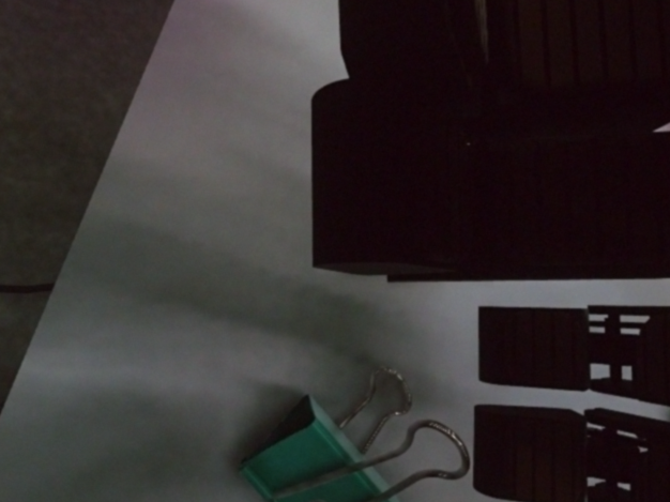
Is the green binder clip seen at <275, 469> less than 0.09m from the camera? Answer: Nope
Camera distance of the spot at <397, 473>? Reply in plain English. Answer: In camera coordinates, the spot at <397, 473> has a depth of 0.136m.
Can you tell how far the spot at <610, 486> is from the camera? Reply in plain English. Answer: The distance between the camera and the spot at <610, 486> comes out to 0.102m.
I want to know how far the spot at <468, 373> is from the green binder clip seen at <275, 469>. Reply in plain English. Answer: Taking depth into account, the spot at <468, 373> and the green binder clip seen at <275, 469> are 0.080m apart.
